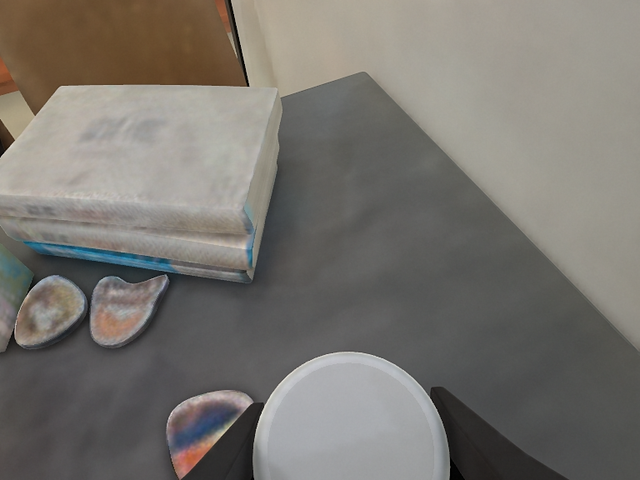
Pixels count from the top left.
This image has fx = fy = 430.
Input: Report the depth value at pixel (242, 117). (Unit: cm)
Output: 38.4 centimetres.
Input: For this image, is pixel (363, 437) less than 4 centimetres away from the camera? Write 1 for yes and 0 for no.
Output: 0
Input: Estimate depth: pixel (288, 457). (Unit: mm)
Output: 84 millimetres.
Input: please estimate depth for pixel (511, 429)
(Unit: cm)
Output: 28.9 centimetres.
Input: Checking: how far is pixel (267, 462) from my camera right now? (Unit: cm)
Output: 8.3 centimetres.
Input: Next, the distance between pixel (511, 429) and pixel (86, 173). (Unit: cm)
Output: 37.5 centimetres.
